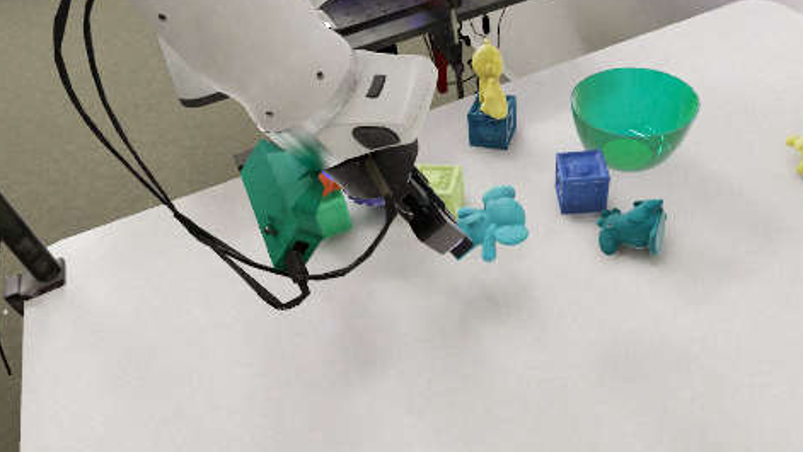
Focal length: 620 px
The Euclidean distance from the blue toy elephant at (496,214) to the green bowl at (604,113) measures 31.7 centimeters.
The blue toy elephant lies at roughly 60.2 centimeters from the camera.
The depth at the teal toy at (648,219) is 66.5 centimeters.
Edge to edge, the green bowl at (604,113) spans about 13.8 centimeters.
